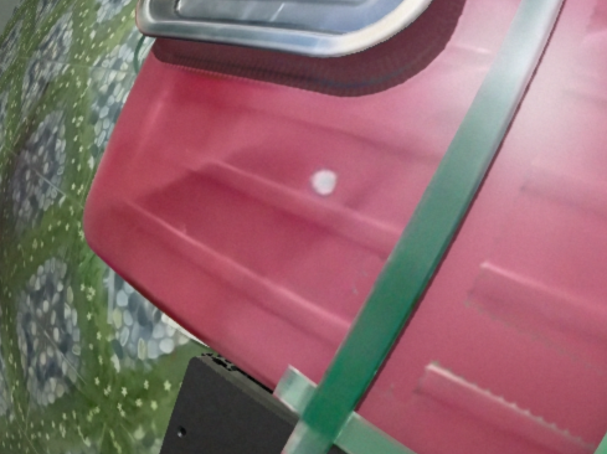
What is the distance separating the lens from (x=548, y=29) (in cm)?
13.9

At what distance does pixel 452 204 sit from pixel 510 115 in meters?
0.038

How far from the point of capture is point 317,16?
0.198 m

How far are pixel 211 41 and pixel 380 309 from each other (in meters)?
0.150

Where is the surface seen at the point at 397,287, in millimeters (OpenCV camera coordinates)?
(32, 21, 153)

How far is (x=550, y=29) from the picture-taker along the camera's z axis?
13.9 cm

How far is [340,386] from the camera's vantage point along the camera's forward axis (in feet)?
0.515

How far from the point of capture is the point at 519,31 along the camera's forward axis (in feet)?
0.477

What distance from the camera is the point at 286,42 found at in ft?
0.592

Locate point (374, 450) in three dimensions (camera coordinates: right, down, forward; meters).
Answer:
(0.023, 0.079, 0.146)

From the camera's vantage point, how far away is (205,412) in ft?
0.969

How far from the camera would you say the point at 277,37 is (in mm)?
184

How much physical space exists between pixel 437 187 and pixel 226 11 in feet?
0.535

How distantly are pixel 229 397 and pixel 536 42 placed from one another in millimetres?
269

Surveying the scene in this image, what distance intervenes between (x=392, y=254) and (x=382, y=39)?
80mm

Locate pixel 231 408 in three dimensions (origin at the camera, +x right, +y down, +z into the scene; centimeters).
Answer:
(-5.0, 12.0, 28.4)

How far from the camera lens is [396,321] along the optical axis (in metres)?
0.151
